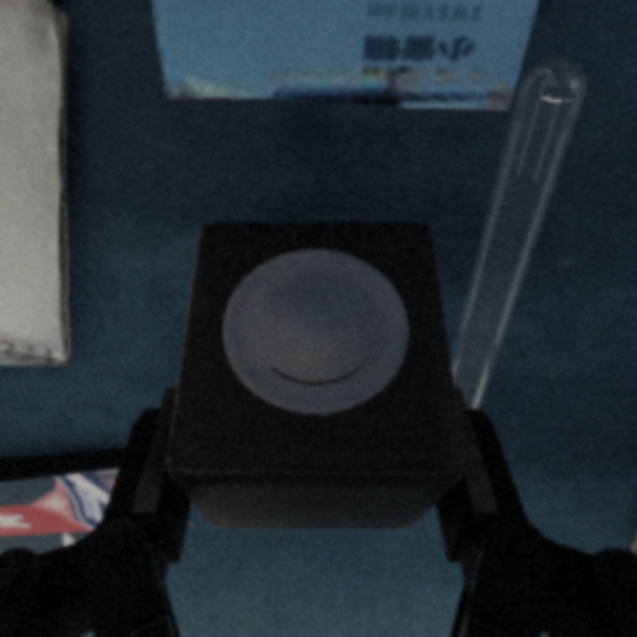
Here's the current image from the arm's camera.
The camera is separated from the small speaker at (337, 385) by 11.0 centimetres.
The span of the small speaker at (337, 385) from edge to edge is 5.9 centimetres.
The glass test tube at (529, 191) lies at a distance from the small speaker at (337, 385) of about 11.0 centimetres.
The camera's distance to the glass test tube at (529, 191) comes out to 17.4 centimetres.
